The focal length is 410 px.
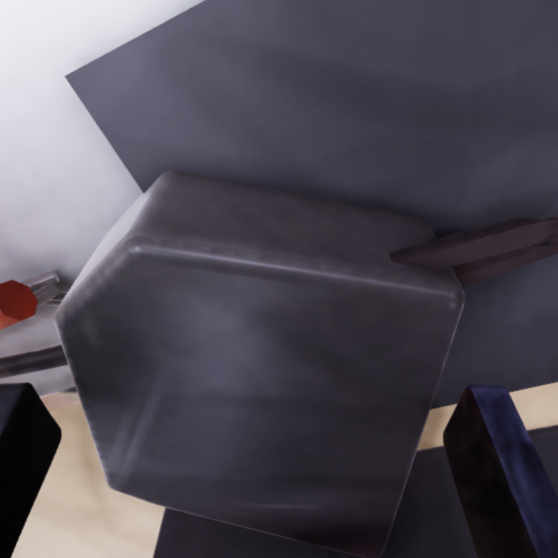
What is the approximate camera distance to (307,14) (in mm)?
64

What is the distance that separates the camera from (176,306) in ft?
0.23

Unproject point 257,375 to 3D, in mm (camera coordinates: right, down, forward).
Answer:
(-4, 19, 80)

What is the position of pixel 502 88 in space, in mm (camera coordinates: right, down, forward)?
(39, -33, 70)

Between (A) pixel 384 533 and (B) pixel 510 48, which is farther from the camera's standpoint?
(A) pixel 384 533

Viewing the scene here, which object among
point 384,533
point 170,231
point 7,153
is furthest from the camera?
point 384,533

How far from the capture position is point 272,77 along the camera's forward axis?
0.229 ft

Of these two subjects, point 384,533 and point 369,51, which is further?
point 384,533

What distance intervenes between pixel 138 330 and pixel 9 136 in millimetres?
52

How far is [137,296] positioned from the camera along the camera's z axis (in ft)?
0.22

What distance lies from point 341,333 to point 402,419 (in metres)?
0.03

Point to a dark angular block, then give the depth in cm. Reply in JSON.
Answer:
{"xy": [247, 304], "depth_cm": 6.9}

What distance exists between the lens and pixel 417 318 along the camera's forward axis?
70 mm

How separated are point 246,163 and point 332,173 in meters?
0.02

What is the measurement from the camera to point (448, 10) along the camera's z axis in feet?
0.21

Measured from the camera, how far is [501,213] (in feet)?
0.28

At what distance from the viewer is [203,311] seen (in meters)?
0.07

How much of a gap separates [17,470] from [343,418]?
64mm
